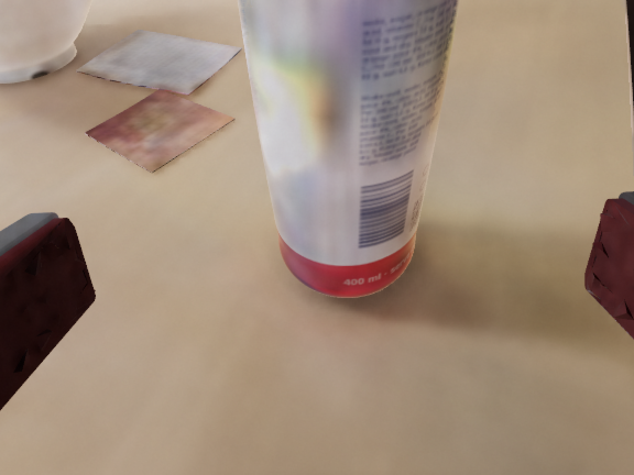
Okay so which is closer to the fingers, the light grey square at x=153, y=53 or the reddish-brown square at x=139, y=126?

the reddish-brown square

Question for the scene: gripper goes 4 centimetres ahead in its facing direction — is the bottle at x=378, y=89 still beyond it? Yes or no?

yes

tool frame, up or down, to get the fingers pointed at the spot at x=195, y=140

down

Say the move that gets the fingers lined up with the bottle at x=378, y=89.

1.1 centimetres right and 1.9 centimetres up

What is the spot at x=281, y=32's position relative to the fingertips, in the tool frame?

1.3 centimetres left, 3.3 centimetres up and 5.2 centimetres forward

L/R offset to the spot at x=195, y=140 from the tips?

9.0 centimetres left

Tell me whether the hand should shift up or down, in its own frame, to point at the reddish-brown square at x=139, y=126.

down

